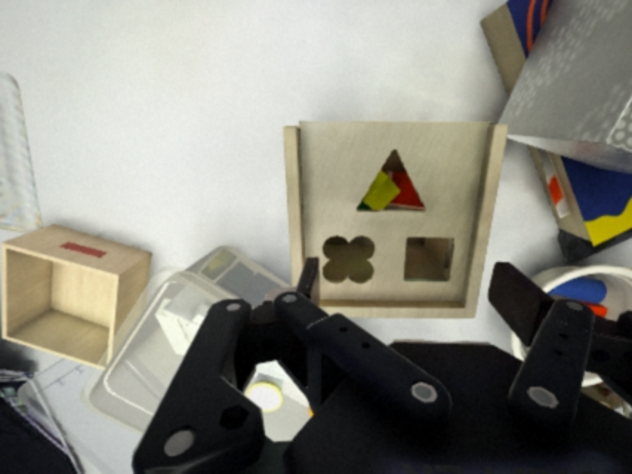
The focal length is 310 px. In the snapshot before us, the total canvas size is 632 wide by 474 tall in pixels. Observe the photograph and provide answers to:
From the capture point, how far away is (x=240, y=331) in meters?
0.099

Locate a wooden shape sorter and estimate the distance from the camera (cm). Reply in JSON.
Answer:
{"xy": [440, 251], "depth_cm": 28.8}

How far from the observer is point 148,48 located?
1.049 feet

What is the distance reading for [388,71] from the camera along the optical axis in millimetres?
304

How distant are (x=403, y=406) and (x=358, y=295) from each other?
18.0 centimetres

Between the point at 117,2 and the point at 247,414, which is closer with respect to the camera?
the point at 247,414

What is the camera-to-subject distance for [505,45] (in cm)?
26.5

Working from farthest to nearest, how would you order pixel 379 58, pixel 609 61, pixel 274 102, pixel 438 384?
pixel 274 102 > pixel 379 58 > pixel 609 61 > pixel 438 384

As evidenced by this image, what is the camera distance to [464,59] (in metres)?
0.294

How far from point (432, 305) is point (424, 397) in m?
0.181

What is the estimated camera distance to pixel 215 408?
0.069m

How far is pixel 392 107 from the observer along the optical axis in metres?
0.315

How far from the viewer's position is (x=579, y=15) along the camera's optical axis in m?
0.198

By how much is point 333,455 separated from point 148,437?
0.120 ft

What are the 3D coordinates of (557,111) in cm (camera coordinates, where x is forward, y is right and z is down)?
(19.5, 16.0, -8.2)

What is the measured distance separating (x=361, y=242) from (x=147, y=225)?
0.257m

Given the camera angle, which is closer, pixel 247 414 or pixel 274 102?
pixel 247 414

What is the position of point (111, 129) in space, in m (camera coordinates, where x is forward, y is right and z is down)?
(0.351, -0.218, -0.115)
